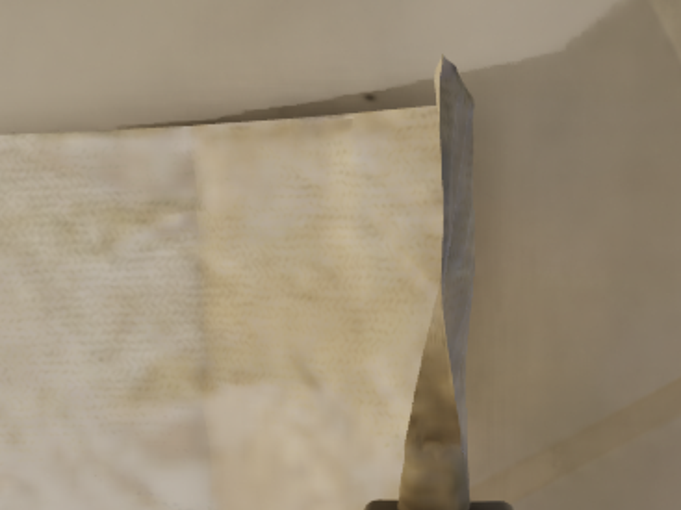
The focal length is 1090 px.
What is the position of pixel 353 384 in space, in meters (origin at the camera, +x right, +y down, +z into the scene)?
(0.003, 0.027, 0.228)

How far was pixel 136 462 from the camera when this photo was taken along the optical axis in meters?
0.257

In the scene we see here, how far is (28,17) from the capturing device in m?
0.254

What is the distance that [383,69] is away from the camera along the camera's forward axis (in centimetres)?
24.6

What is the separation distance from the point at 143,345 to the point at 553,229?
3.85 inches

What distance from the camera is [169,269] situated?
0.823 ft

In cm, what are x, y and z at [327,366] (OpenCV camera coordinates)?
(-0.3, 2.4, 23.1)

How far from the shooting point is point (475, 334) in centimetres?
24.8

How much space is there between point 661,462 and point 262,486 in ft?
0.297

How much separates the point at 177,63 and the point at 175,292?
0.170 ft

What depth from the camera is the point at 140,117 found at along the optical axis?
0.829 ft

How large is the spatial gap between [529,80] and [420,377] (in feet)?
0.381

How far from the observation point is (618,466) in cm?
24.4

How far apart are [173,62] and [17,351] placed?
0.248 feet

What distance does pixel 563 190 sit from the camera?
24.4 centimetres

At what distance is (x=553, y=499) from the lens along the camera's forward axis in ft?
0.807

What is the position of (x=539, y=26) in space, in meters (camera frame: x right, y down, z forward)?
(0.044, -0.051, 0.242)

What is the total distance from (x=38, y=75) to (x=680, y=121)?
0.478 feet
